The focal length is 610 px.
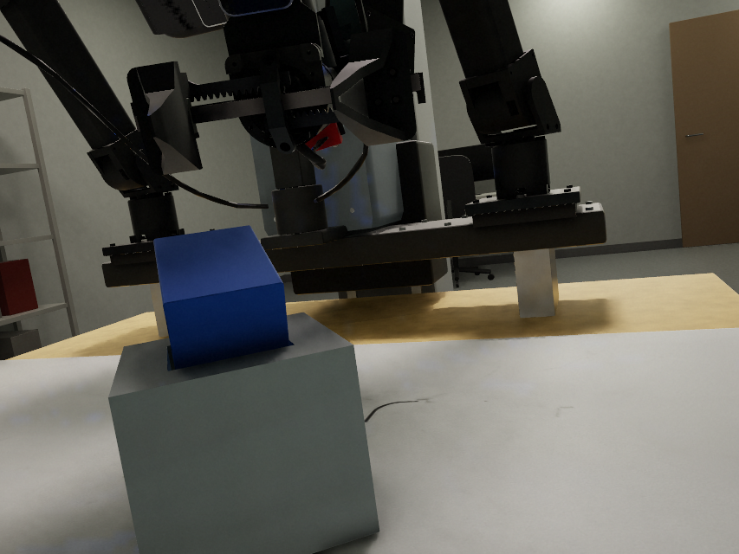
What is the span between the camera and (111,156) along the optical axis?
2.560 ft

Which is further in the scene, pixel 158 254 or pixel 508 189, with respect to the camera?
pixel 508 189

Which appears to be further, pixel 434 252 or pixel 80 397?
pixel 434 252

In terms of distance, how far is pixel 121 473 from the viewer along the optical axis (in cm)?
34.8

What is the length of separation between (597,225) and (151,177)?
1.835 feet

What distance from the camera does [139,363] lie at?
10.05 inches

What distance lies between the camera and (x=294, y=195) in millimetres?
682

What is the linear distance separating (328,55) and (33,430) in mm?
347

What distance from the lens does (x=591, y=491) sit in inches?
10.24

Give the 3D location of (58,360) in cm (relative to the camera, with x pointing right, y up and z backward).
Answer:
(-34.7, -9.3, -68.0)

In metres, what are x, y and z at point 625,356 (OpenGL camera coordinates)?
(0.183, -0.057, -0.432)

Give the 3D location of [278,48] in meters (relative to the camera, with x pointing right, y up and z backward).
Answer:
(-0.054, 0.136, -0.360)

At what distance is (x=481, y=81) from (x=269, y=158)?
0.279 meters

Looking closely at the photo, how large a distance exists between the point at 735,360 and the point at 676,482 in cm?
17.7

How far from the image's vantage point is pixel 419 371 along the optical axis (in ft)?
1.511

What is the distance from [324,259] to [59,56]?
0.398m

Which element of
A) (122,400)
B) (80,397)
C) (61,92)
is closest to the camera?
(122,400)

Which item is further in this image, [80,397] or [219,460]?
[80,397]

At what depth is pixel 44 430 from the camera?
0.442 m

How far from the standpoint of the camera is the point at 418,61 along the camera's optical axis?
3.134 ft

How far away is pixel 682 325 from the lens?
582mm

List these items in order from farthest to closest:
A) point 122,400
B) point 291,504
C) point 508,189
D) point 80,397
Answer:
1. point 508,189
2. point 80,397
3. point 291,504
4. point 122,400

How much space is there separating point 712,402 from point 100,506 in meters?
0.331
